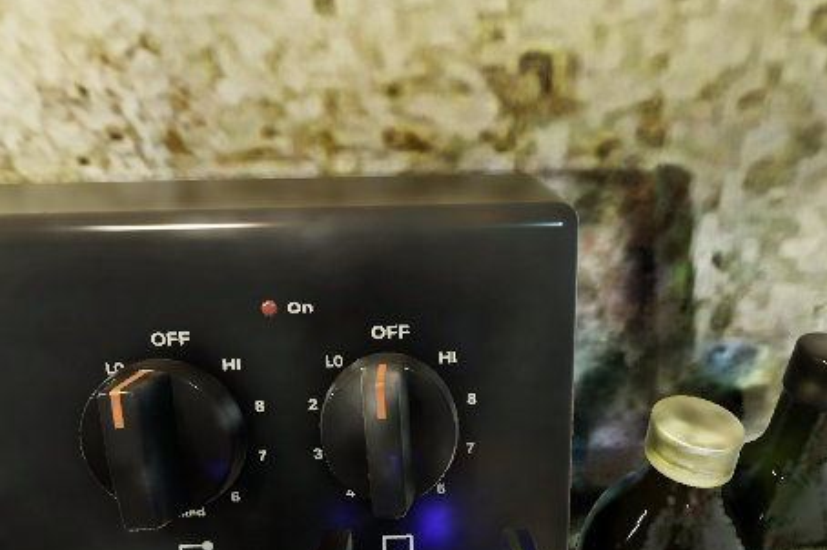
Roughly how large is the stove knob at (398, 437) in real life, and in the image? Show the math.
Real size: about 5.0 cm
Edges: (338, 377), (440, 479)
Size in the image = sqrt((440 - 338)^2 + (479 - 377)^2) = 144 px
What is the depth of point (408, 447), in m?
0.182
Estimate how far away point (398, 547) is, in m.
0.209
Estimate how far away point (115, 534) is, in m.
0.203
